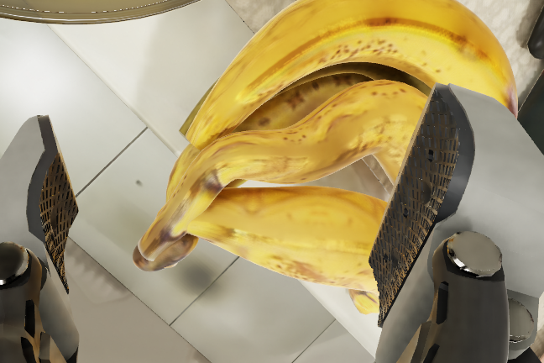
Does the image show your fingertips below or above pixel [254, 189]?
Above
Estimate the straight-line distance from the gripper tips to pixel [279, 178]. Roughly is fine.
9 centimeters
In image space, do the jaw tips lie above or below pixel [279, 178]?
Above
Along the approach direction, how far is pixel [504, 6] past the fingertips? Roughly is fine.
21 centimeters
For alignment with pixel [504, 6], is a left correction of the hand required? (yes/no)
No
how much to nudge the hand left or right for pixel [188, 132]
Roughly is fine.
2 centimeters to the left
